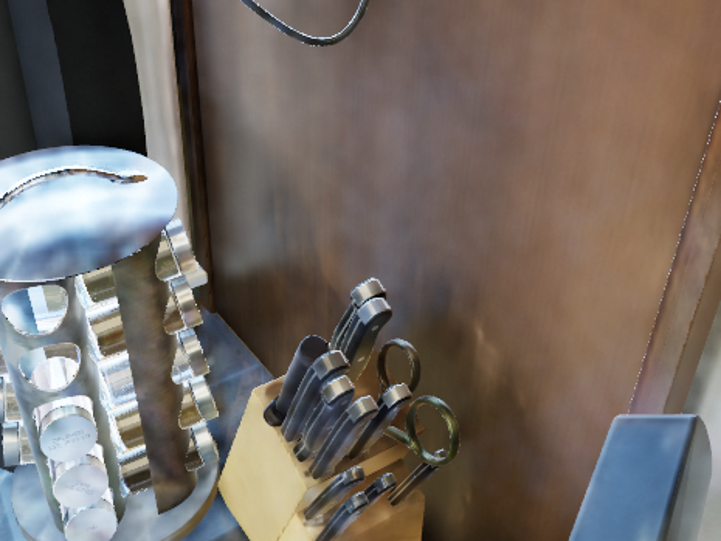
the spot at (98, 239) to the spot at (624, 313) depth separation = 116 millimeters
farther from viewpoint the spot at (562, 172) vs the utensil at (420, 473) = the utensil at (420, 473)
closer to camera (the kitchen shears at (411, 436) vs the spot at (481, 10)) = the spot at (481, 10)
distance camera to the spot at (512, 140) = 575 millimeters
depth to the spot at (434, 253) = 689 millimeters
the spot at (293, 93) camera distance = 786 millimeters
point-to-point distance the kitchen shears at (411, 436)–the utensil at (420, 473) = 35 millimeters
